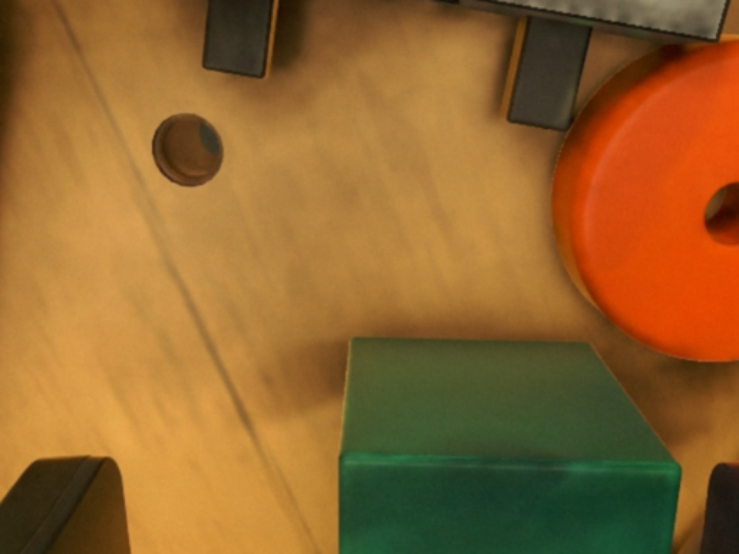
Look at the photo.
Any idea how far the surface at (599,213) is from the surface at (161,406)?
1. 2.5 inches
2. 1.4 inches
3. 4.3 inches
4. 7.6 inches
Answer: 1.
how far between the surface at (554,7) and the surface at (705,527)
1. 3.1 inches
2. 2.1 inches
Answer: 2.
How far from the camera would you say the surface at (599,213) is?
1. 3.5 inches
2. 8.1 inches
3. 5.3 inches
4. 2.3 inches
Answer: 1.
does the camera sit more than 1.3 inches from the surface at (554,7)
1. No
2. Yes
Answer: 2.
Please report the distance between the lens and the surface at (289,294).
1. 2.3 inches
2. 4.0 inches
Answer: 2.
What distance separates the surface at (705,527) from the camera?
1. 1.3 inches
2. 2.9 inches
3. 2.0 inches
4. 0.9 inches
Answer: 2.
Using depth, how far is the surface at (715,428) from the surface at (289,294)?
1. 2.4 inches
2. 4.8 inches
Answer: 1.
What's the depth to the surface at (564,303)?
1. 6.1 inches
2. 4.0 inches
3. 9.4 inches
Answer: 2.
